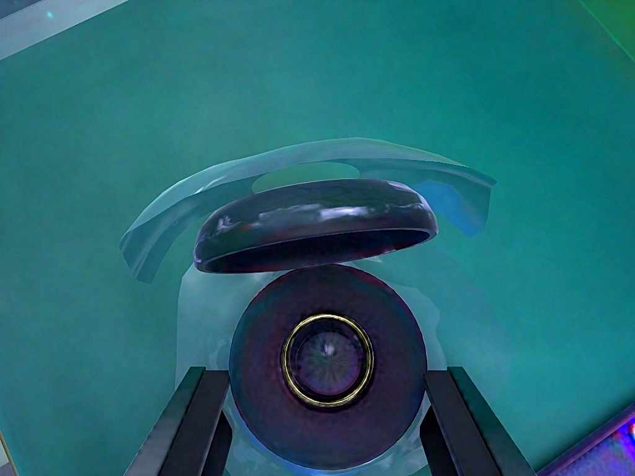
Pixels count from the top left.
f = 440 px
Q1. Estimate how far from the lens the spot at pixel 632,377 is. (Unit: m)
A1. ~0.159 meters

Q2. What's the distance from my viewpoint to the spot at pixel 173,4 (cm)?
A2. ~19.6 centimeters

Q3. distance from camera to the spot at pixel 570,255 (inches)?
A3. ~6.7 inches

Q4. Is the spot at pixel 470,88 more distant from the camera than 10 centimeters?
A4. Yes

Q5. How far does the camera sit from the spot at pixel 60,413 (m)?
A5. ~0.153 meters

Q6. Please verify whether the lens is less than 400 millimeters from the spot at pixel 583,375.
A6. Yes

